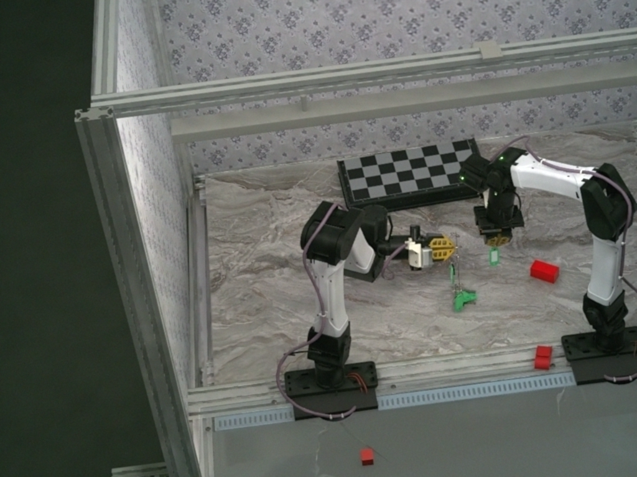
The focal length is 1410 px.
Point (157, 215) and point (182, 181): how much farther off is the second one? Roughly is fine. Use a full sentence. In this image, point (182, 181) is behind point (157, 215) by roughly 0.6 m.
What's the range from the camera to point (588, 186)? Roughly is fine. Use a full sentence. The distance from the camera to point (588, 186) is 2.8 m.
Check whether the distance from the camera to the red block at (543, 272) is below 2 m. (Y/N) N.
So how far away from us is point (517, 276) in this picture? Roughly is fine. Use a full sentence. From where the picture was taken, point (517, 276) is about 3.3 m away.
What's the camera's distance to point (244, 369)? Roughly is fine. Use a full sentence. Along the camera's viewing axis, point (244, 369) is 3.1 m out.
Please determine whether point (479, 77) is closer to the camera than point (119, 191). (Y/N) N.
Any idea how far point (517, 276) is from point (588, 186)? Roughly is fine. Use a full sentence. The estimated distance from point (588, 186) to point (517, 276) is 0.5 m.
